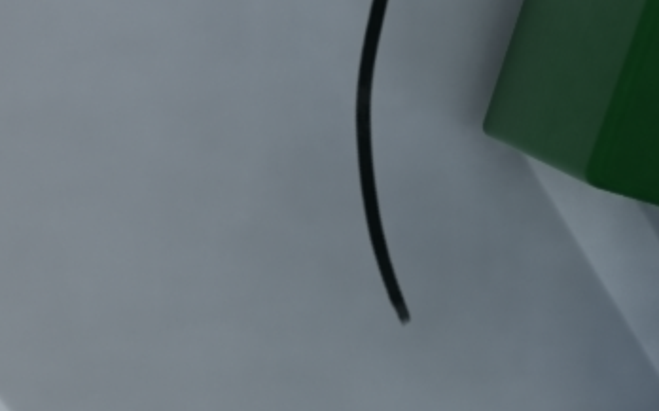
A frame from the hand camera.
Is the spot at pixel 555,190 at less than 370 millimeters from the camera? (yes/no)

yes

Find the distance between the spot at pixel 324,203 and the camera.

147 millimeters

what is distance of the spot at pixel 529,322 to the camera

153 millimeters

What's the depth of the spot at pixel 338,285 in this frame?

149 millimeters

